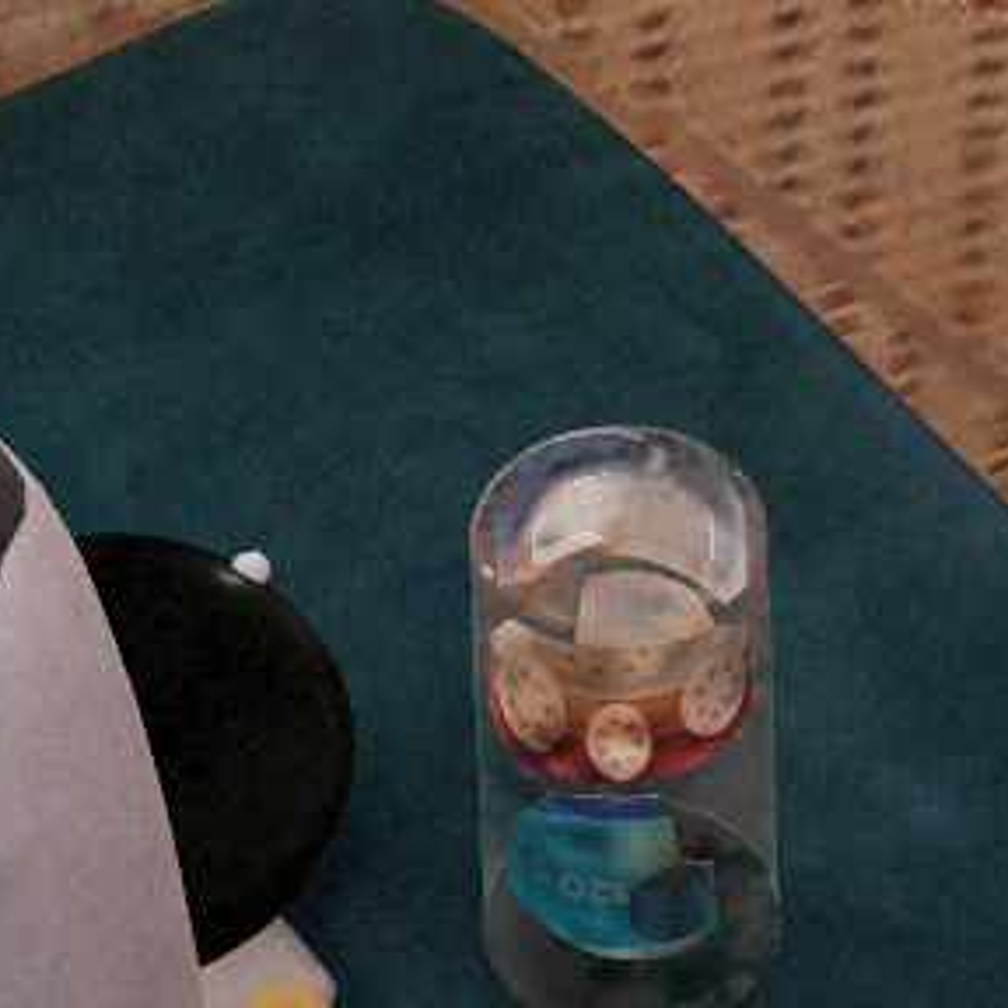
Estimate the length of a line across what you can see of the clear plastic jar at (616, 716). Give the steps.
Actual size ≈ 5.5 cm
Endpoints: (476, 721), (773, 712)
Size in pixels = √((773 - 476)² + (721 - 712)²) = 297 px
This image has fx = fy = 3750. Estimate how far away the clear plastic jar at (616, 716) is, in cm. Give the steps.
Distance = focal length · actual size / size in pixels = 3750 · 5.5 / 297 = 69.4 cm
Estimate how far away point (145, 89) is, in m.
0.933
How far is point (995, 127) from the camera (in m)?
1.113
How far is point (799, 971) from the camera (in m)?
0.744
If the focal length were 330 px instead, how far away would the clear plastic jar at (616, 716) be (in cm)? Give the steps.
Distance = focal length · actual size / size in pixels = 330 · 5.5 / 297 = 6.1 cm
